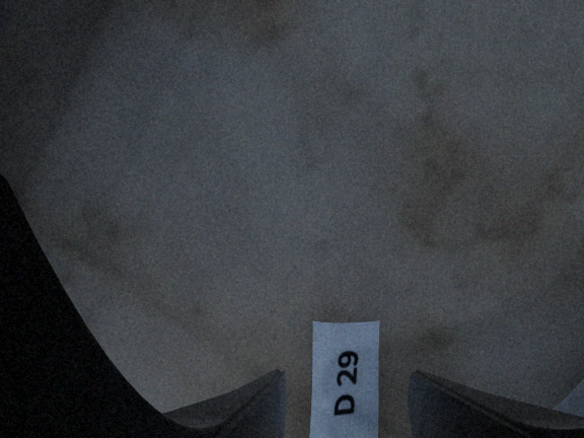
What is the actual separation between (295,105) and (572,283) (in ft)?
0.295

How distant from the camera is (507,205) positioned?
0.449 feet

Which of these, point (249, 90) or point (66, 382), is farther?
point (249, 90)

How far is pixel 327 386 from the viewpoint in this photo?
0.143 m

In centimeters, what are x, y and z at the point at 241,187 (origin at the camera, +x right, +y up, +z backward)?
(-1.3, 0.9, -14.0)

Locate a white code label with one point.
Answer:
(338, 381)

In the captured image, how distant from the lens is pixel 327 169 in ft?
0.454

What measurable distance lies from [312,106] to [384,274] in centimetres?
4.9

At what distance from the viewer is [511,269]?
0.457 ft

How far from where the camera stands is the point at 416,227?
139 mm

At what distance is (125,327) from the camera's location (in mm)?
148

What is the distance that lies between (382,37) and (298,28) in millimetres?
22

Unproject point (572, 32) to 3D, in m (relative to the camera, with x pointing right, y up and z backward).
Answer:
(0.072, 0.048, -0.130)

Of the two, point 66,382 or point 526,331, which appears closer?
point 66,382

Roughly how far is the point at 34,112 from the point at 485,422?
5.13 inches

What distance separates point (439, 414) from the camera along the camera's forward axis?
9.6cm

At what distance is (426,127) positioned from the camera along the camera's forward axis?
0.135 metres
